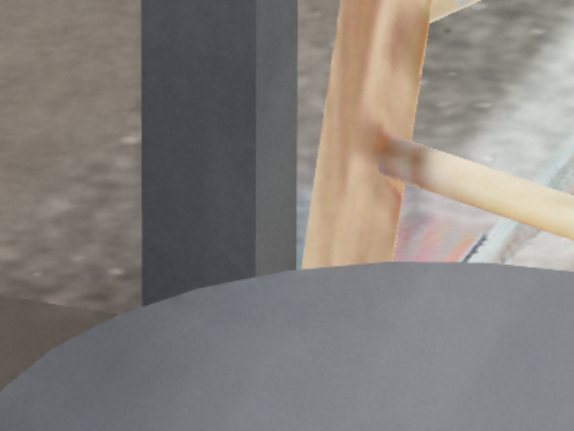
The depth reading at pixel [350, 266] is 2.36 meters.
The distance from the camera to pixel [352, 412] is 2.26 meters.
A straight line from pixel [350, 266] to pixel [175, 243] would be 0.22 meters long.
